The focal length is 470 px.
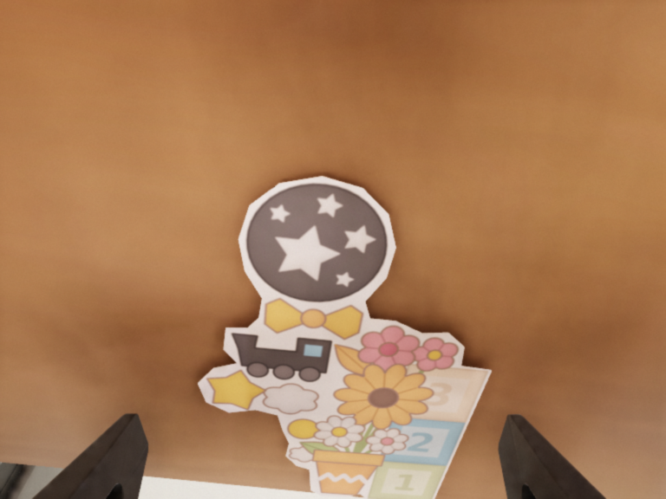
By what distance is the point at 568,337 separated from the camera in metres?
0.115

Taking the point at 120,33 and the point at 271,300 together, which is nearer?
the point at 120,33

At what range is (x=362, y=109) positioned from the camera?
0.277ft

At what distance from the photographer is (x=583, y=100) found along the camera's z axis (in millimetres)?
84

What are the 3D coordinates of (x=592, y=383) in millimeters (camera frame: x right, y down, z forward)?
(68, 35, 124)

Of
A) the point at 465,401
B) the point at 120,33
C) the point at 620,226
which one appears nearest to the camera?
the point at 120,33

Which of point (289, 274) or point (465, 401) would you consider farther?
point (465, 401)

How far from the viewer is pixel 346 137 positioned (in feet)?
0.286

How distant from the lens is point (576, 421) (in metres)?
0.132

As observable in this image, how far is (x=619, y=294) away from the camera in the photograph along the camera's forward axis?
0.353 feet

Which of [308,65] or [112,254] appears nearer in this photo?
[308,65]

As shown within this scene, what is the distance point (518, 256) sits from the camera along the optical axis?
0.334ft

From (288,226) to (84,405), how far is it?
82 millimetres

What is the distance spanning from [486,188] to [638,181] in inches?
1.15

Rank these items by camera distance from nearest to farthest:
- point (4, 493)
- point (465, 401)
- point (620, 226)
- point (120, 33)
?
point (120, 33)
point (620, 226)
point (465, 401)
point (4, 493)

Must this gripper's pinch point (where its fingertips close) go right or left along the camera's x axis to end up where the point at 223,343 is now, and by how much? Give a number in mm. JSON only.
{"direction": "left", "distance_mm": 24}

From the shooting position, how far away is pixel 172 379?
0.123 meters

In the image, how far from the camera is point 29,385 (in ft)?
0.406

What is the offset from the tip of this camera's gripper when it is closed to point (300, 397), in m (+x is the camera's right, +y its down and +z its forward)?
(-0.006, -0.006, 0.005)

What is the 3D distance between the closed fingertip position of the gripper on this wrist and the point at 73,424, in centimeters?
7.2

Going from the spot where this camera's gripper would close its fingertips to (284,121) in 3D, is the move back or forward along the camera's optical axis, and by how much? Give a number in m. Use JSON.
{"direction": "back", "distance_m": 0.033}

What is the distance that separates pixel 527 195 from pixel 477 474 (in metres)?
0.096

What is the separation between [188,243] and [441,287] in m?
0.056

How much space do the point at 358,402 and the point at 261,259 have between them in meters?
0.051

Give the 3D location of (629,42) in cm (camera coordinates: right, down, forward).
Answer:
(4.9, -3.4, 7.8)

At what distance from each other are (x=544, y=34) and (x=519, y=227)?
0.037 metres

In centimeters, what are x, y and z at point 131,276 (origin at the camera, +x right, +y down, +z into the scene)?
(-4.5, 0.6, 10.5)
